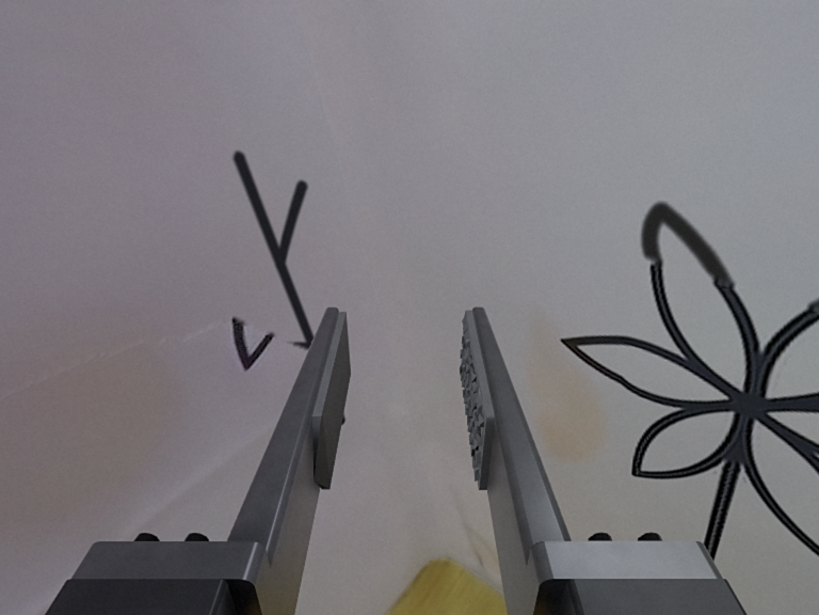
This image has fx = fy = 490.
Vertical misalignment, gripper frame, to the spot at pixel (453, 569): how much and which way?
down by 34.8 centimetres
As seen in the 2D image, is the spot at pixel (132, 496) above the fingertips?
no
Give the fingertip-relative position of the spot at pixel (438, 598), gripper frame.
right by 2.6 centimetres, down by 35.3 centimetres, forward by 12.0 centimetres
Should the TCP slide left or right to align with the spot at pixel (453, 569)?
right
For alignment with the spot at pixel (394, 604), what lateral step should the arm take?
left by 1.5 centimetres
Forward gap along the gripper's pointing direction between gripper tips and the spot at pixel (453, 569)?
14.4 centimetres
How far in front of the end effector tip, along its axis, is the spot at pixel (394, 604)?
11.9 centimetres
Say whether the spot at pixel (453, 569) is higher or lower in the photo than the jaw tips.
lower
